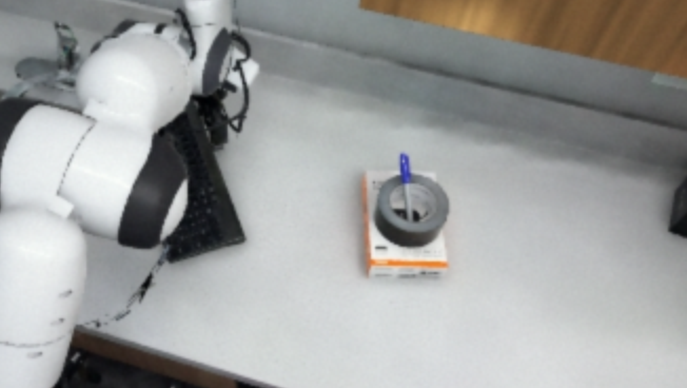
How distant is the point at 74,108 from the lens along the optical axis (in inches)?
50.73

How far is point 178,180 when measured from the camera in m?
0.65

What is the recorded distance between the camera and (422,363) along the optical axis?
3.499 feet

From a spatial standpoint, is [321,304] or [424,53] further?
[424,53]

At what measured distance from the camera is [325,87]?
1.38m

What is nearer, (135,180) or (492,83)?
(135,180)

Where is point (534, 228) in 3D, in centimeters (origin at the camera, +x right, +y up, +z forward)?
(33.2, -6.2, 123.5)

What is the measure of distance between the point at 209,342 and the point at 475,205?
1.752 feet

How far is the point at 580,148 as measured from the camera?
135.2cm

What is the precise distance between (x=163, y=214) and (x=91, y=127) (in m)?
0.11

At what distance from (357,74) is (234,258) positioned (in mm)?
445

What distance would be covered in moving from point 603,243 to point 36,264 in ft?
3.21

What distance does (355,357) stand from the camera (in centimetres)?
105.9

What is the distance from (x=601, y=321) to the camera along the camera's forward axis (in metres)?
1.15

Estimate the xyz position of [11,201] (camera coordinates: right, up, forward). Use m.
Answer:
(-0.310, -0.007, 0.602)

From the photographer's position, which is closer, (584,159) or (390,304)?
(390,304)

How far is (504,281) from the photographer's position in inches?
45.96
